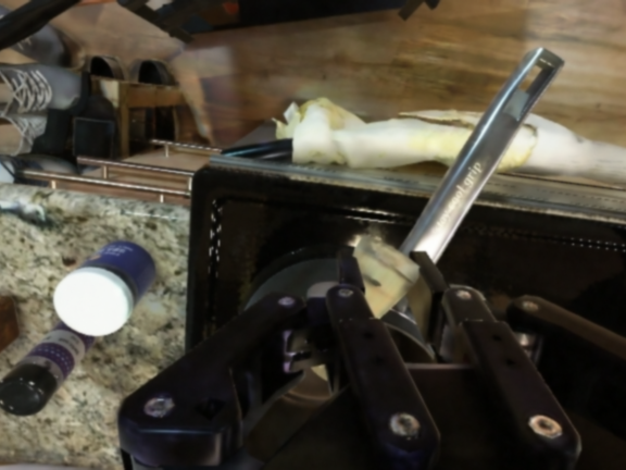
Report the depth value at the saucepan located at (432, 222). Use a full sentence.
The saucepan located at (432, 222) appears at a camera distance of 266 millimeters.
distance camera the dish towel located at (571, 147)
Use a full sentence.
The distance from the camera to the dish towel located at (571, 147) is 418 millimeters.
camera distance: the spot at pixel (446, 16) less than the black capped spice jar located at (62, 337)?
no
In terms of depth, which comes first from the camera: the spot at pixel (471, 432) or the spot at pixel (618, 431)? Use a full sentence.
In the depth comparison of the spot at pixel (471, 432) and the spot at pixel (618, 431), the closer one is the spot at pixel (471, 432).
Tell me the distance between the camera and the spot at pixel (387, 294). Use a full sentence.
The z-distance from the camera to the spot at pixel (387, 294) is 169 millimeters.
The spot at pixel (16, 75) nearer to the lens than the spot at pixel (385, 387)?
no
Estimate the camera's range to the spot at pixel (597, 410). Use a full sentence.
Looking through the camera, the spot at pixel (597, 410) is about 105 millimeters away.
